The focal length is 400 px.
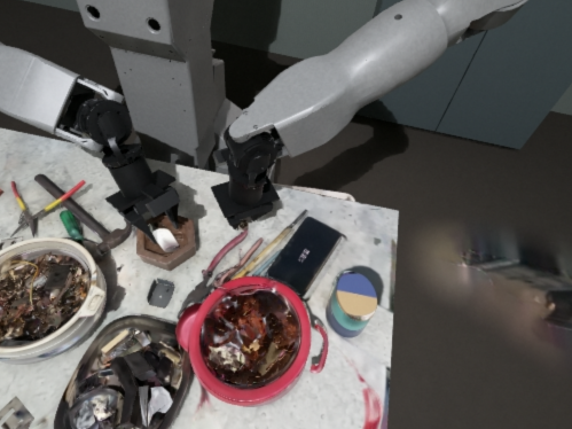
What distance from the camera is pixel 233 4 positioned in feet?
7.39

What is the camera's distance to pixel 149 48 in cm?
83.2

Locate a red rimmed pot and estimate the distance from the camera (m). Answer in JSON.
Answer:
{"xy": [186, 338], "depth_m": 0.590}

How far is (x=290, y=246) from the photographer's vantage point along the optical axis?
2.511 feet

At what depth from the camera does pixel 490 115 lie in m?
1.93

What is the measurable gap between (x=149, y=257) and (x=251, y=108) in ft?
1.06

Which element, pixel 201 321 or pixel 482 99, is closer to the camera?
pixel 201 321

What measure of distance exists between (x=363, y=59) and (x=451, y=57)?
1440 millimetres

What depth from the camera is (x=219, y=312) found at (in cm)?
62.7

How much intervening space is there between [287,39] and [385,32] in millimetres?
1984

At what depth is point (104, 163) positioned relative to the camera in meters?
0.61

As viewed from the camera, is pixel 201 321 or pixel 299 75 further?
pixel 201 321

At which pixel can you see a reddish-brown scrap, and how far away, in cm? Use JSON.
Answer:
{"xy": [247, 306], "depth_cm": 62.9}

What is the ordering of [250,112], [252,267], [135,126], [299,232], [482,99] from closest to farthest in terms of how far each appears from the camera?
[250,112]
[252,267]
[299,232]
[135,126]
[482,99]

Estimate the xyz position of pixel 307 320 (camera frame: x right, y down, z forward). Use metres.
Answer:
(0.034, 0.164, 0.614)

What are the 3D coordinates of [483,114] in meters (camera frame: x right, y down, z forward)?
(0.968, -0.491, 1.928)

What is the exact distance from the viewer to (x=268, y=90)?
55.9 cm

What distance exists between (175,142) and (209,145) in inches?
5.55

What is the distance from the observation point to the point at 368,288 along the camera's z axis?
63.2 centimetres
